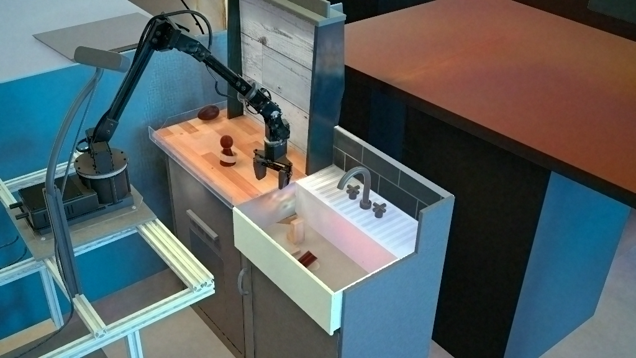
distance camera point column 183, row 40
Answer: roughly 1.17 meters
distance camera point column 104, row 286
Answer: roughly 1.94 meters
distance camera point column 189, row 321
Answer: roughly 1.89 meters
